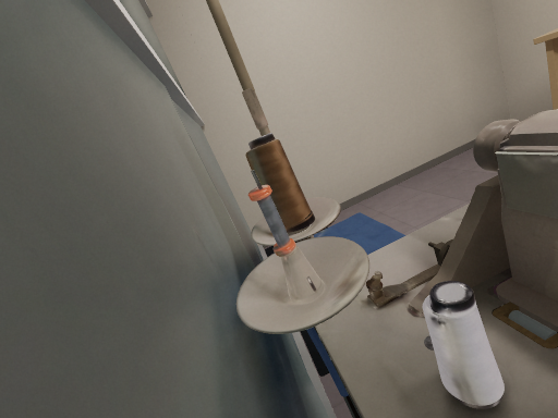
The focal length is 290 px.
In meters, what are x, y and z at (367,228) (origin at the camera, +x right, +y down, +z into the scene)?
(0.244, 0.052, 0.793)

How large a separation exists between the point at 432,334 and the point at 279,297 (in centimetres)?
15.1

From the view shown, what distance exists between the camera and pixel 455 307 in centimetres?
24.7

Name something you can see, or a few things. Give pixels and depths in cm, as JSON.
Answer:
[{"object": "thin grey thread spool", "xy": [270, 210], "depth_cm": 23.3}, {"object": "beige thread stand", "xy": [303, 279], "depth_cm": 24.7}, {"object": "white cylinder", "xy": [456, 336], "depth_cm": 25.6}]

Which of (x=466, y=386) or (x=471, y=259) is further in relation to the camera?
(x=471, y=259)

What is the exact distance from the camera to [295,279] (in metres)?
0.25

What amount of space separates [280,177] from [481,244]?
295 mm

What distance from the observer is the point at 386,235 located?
717 mm

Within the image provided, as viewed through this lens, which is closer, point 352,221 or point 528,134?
point 528,134

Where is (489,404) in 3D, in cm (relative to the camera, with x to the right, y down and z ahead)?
(19.8, 18.4, 27.1)

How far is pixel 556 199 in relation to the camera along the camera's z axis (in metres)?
0.29

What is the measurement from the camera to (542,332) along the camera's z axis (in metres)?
0.32

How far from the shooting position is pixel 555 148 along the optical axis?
0.911 ft

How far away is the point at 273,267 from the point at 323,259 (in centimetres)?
5.4

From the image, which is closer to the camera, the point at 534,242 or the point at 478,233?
the point at 534,242

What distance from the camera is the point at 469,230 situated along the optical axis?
1.312 ft

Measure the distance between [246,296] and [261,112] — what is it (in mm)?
267

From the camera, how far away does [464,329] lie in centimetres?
25.2
